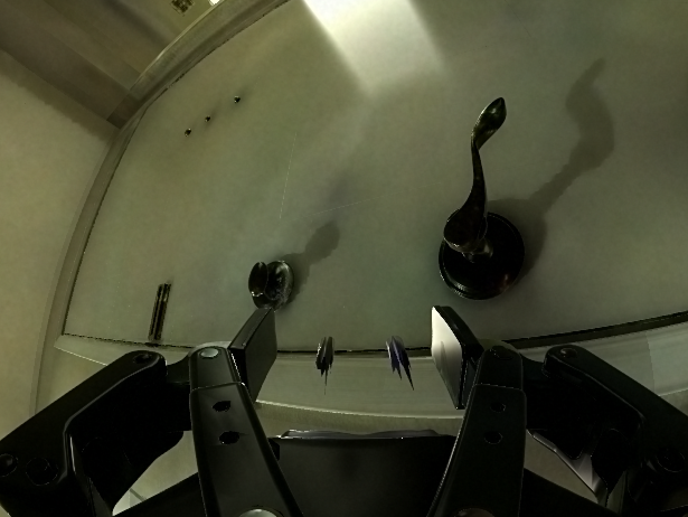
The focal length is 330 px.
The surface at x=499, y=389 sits 57mm from the camera.
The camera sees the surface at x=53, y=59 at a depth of 872mm.
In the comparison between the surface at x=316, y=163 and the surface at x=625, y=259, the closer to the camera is the surface at x=625, y=259.
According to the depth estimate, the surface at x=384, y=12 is 446mm from the camera.
